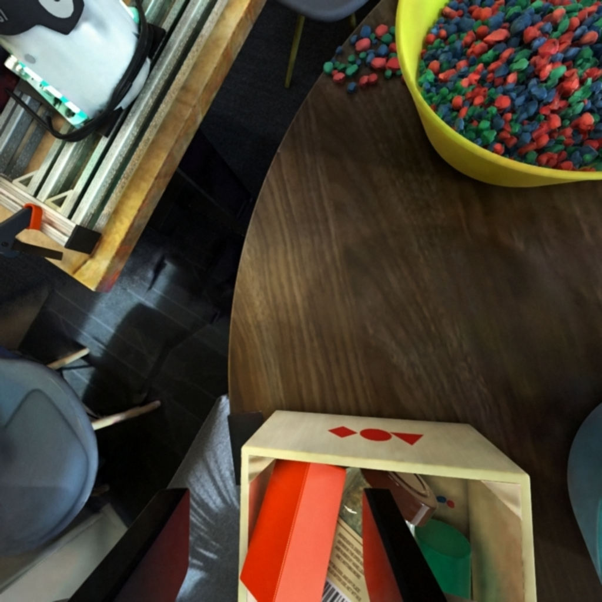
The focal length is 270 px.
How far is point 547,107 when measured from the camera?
141 mm

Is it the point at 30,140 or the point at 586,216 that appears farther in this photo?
the point at 30,140

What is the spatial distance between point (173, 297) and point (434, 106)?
145.9 centimetres

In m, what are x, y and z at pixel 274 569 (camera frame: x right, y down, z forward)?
(-0.012, 0.118, 0.120)

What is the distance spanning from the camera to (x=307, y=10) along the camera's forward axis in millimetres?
934

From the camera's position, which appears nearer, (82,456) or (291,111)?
(82,456)

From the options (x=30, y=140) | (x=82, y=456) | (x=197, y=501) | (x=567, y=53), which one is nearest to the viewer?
(x=567, y=53)

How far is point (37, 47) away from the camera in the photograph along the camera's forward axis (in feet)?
1.00

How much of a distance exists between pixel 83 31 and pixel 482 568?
59.7 cm

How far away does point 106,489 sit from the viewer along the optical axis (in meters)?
1.39

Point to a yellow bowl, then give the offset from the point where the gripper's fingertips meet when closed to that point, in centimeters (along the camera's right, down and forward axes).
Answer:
[409, 16], offset (6.7, -21.5, 7.9)

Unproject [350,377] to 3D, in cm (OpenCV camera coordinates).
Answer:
(3.5, 5.5, 19.6)

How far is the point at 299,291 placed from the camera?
209 mm

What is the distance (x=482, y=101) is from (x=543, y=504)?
240 mm

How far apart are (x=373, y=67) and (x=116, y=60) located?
0.35m

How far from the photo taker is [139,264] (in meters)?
1.48

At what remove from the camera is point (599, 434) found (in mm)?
131

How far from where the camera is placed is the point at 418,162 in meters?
0.20
